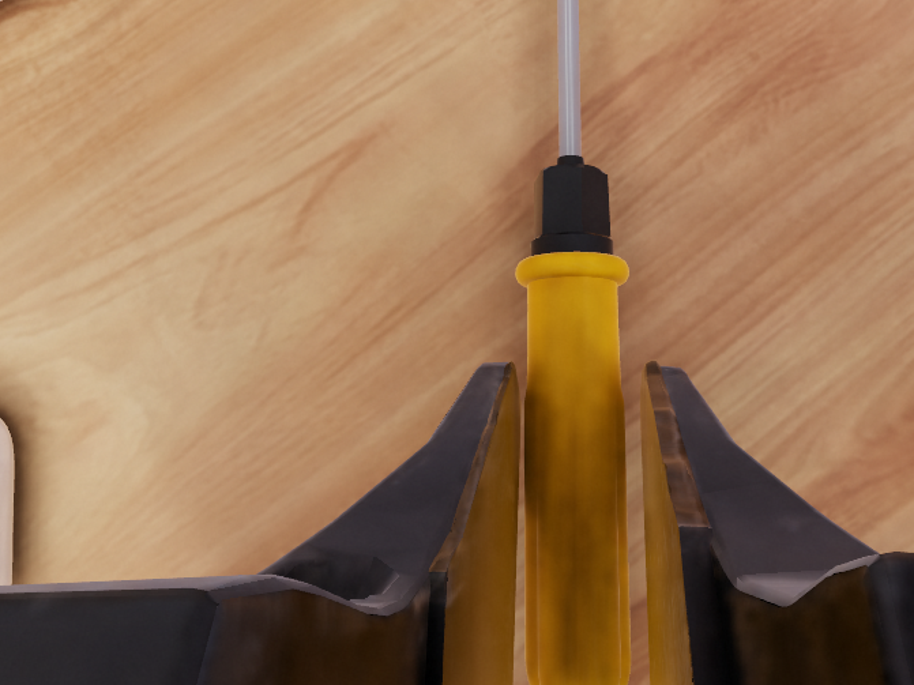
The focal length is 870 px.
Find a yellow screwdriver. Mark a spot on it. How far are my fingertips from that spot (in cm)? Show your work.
Where the fingertips would meet: pixel (573, 362), depth ~ 14.1 cm
Yellow screwdriver: pixel (580, 651), depth ~ 13.2 cm
Ahead = object depth - fingertip depth = 13.2 - 14.1 = -0.9 cm
Right of the fingertips ~ 0.1 cm
Down from the fingertips ~ 4.3 cm
Straight-line distance = sqrt(ahead**2 + right**2 + down**2) = sqrt((-0.9)**2 + 0.1**2 + 4.3**2) = 4.4 cm
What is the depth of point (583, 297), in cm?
14.3
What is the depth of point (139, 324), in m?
0.186
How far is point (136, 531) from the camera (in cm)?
18.5
